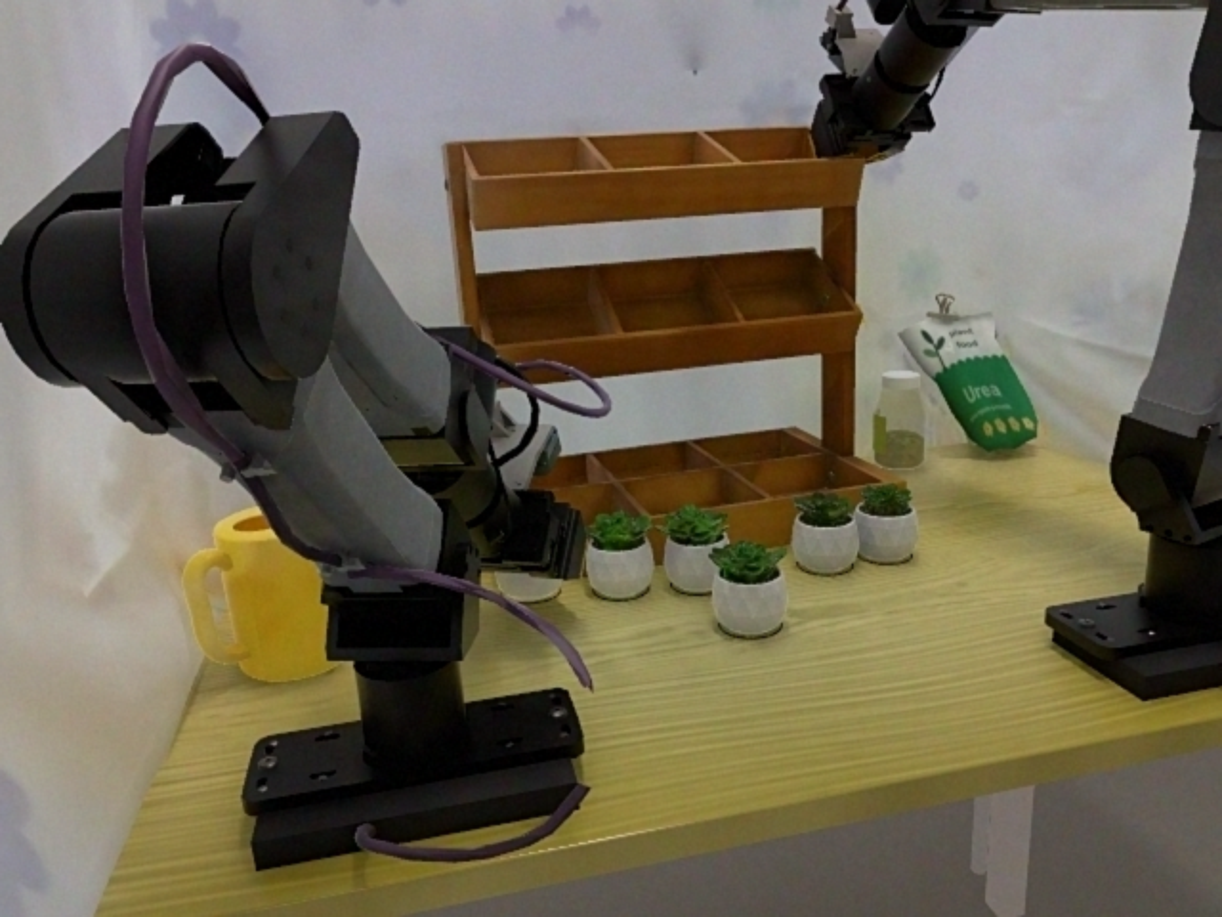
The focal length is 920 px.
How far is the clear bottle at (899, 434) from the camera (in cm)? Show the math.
Real size ≈ 9.7 cm
Edge pixels: (899, 389), (899, 469)
Size in pixels = 469 - 389 = 80 px
Depth = focal length · real size / size in pixels = 920 · 9.7 / 80 = 111.5 cm
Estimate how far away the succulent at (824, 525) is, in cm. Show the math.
Real size ≈ 7.2 cm
Edge pixels: (824, 495), (824, 572)
Size in pixels = 572 - 495 = 77 px
Depth = focal length · real size / size in pixels = 920 · 7.2 / 77 = 86.0 cm
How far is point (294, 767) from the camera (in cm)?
54.7
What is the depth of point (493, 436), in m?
0.748
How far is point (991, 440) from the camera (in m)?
1.125
